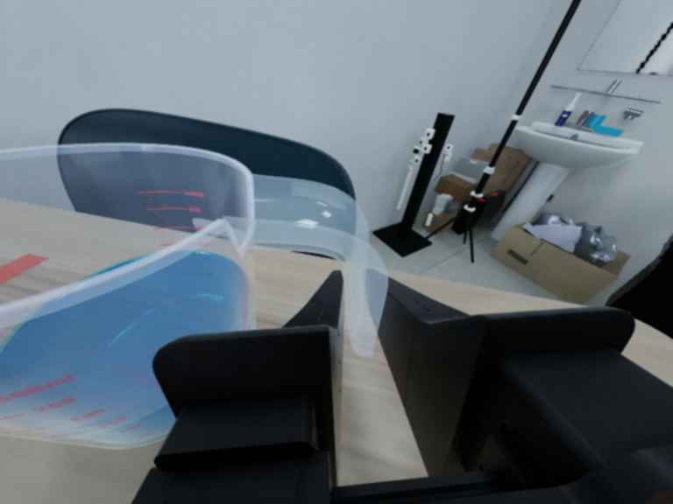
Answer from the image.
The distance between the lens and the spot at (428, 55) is 104.1 cm.
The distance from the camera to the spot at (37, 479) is 9.2 cm.
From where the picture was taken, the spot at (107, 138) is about 31.1 cm away.
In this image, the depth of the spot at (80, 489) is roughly 9.1 cm.
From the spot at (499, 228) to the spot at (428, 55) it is 125.4 cm.
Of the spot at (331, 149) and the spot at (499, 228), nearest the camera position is the spot at (331, 149).
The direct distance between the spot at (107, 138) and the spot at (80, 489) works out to 40.5 cm.
